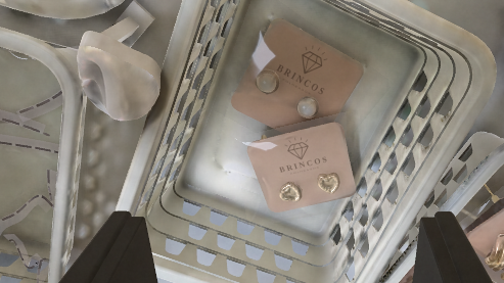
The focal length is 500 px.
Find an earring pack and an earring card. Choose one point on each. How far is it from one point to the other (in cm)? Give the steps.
Earring pack: pixel (276, 180), depth ≈ 25.5 cm
Earring card: pixel (278, 47), depth ≈ 23.7 cm
Difference across the image ≈ 6.3 cm
Depth difference = 25.5 - 23.7 = 1.8 cm
Straight-line distance = √(difference across the image² + depth difference²) = √(6.3² + 1.8²) = 6.6 cm
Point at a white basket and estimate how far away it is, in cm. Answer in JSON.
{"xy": [5, 65], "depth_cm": 24.7}
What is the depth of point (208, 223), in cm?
26.6
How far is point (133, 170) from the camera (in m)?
0.209
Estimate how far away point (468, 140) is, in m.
0.269
